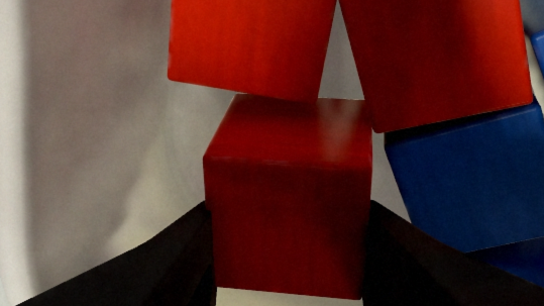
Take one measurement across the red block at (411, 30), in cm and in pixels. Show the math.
True size ≈ 3.1 cm
Edge pixels: (350, 43), (520, 9)
Size in the image = sqrt((520 - 350)^2 + (43 - 9)^2) = 173 px
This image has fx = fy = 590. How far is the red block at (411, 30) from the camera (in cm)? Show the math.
Depth = focal length * true size / size in the image = 590 * 3.1 / 173 = 10.6 cm
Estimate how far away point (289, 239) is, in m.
0.11
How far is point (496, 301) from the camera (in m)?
0.07
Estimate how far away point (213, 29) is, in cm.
11.5
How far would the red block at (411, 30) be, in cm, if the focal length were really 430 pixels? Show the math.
Depth = focal length * true size / size in the image = 430 * 3.1 / 173 = 7.7 cm
